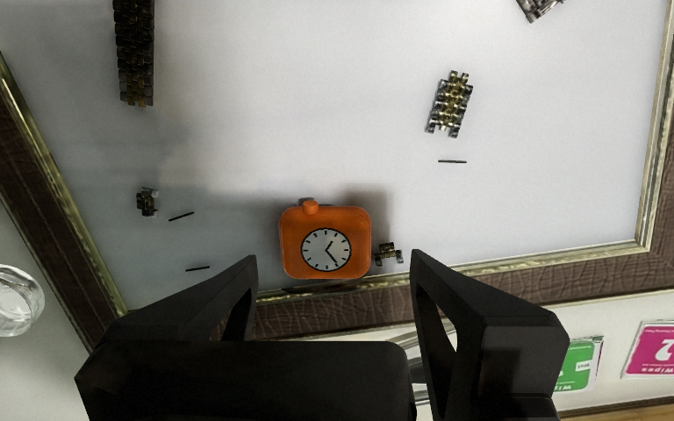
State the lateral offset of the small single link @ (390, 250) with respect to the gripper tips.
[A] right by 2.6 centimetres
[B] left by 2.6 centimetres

[A]

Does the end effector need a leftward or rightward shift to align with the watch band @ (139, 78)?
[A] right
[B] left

[B]

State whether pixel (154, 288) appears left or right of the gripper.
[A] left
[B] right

[A]

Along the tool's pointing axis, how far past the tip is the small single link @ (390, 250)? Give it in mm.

25 millimetres.

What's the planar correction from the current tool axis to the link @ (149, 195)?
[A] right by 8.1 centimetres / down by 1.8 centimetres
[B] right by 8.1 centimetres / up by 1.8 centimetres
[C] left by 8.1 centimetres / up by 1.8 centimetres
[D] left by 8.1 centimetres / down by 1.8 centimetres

[C]

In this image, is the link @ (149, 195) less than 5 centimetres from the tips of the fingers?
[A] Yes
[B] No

[B]

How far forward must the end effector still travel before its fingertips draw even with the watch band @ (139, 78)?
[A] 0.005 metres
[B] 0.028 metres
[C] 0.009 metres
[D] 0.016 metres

[B]

